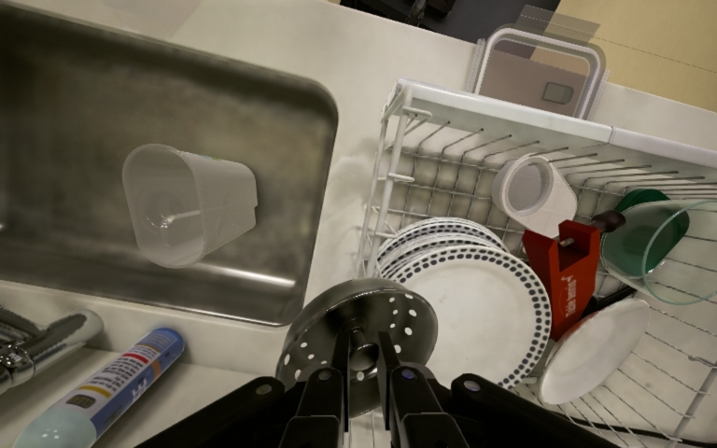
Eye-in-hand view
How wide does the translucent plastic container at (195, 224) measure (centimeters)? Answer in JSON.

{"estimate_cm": 14.0}

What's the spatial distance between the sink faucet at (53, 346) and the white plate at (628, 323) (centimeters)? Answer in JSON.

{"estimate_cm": 92.6}

